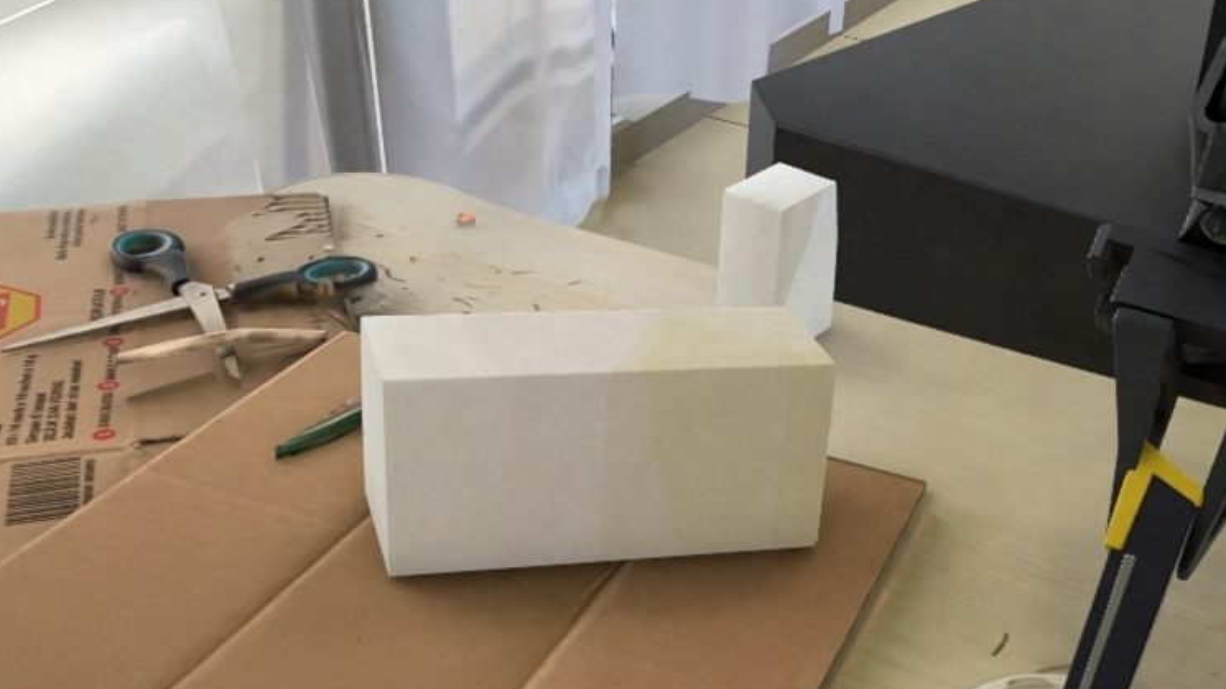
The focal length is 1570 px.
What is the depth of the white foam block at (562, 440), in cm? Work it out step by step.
Real span ≈ 15.6 cm
Edges: (363, 446), (829, 434)
Span in the image = √((829 − 363)² + (446 − 434)²) = 466 px
Distance from the camera = focal length × real span ÷ span in the image = 1570 × 15.6 ÷ 466 = 52.6 cm
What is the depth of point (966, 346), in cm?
73.8
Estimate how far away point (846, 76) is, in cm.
104.9
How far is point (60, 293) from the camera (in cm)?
69.3
